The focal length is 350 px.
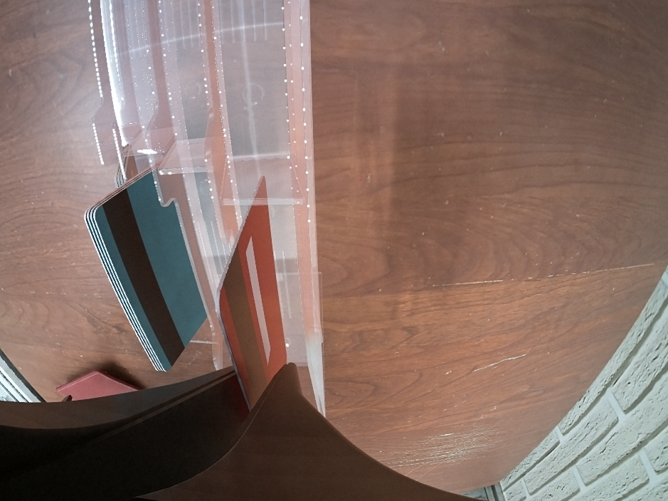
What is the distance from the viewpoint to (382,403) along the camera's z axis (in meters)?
0.306

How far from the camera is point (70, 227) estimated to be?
0.596 ft

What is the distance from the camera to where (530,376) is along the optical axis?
0.307 meters

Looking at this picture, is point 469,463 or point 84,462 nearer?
point 84,462

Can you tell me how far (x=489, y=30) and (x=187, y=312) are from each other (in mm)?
197

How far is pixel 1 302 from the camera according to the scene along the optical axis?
0.713 ft

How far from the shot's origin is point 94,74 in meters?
0.133

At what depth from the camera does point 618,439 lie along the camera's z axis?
0.297m

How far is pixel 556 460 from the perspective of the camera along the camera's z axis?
1.378 feet

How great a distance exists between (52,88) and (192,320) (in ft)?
0.485

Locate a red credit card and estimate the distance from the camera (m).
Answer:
(261, 334), 0.094 m

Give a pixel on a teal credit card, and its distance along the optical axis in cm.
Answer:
[88, 218], 9.6 cm

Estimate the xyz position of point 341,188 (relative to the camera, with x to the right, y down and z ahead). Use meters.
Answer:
(0.004, -0.032, 0.180)

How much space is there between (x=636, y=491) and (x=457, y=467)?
275 millimetres

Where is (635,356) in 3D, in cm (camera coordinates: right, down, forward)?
(34.8, 12.4, 29.0)

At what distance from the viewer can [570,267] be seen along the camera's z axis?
22.3cm

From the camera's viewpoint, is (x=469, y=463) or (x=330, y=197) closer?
(x=330, y=197)

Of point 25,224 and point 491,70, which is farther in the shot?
point 25,224

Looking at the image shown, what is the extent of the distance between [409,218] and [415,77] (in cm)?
7.7
